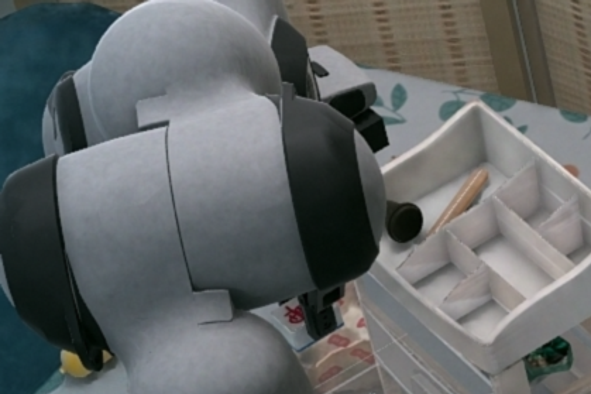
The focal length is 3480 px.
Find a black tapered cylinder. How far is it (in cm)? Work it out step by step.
Position in the image: (408, 216)
Edges: (402, 242), (405, 202)
Span in the image = √((405 − 402)² + (242 − 202)²) = 40 px
Real span ≈ 3.1 cm
Depth = focal length × real span / span in the image = 3480 × 3.1 / 40 = 269.7 cm
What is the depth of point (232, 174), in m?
1.888
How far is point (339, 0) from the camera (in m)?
3.260
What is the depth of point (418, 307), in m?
2.549
